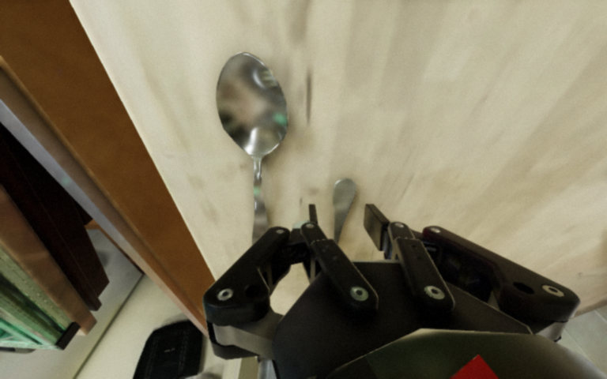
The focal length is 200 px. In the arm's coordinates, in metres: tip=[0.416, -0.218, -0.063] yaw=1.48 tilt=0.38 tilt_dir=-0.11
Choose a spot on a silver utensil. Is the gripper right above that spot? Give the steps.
Silver utensil: at (345, 197)
Spot straight below the gripper: (337, 204)
Offset right in the picture ≈ 0.006 m
Offset up in the picture ≈ 0.008 m
Picture right, in the arm's axes = (cos(yaw), sin(yaw)) = (cos(1.48), sin(1.48)) = (0.091, 0.996)
Picture up, in the arm's axes = (-sin(yaw), cos(yaw)) = (-0.996, 0.091)
Move = offset right × picture right + offset up × picture up = 0.006 × (0.091, 0.996) + 0.008 × (-0.996, 0.091) = (-0.007, 0.007) m
Goal = tip + move = (0.416, -0.218) + (-0.007, 0.007) = (0.409, -0.211) m
Length of the move = √((-0.007)² + 0.007²) = 0.010 m
Lined up (within 0.02 m)? 0.010 < 0.02, so yes
